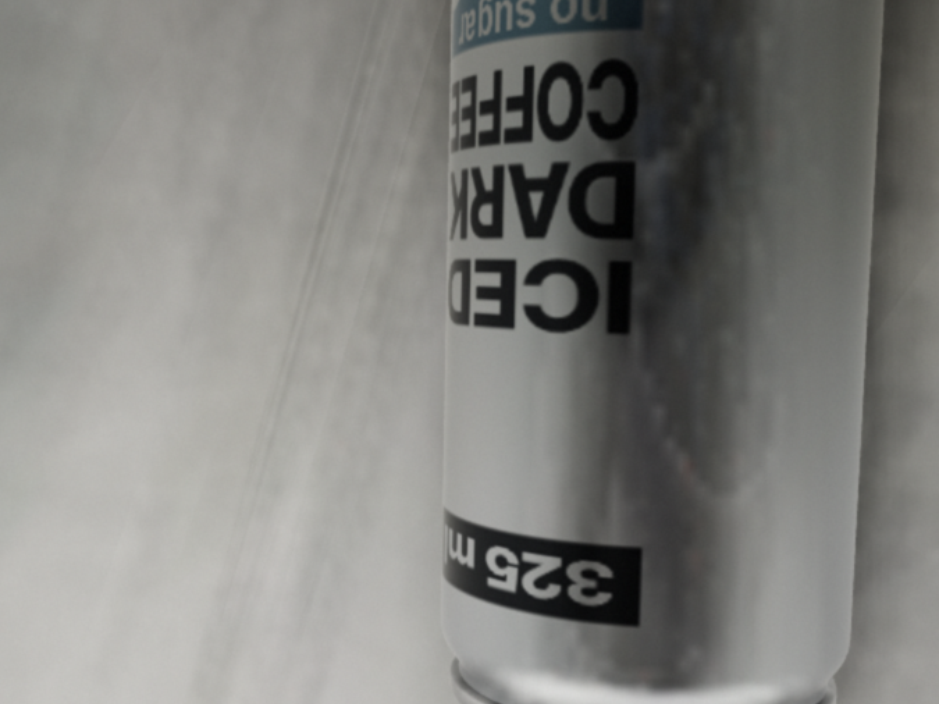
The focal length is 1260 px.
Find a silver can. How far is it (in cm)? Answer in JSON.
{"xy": [711, 96], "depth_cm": 14.1}
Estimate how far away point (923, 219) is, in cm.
18.5
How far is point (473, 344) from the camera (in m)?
0.157
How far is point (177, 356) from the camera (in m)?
0.181
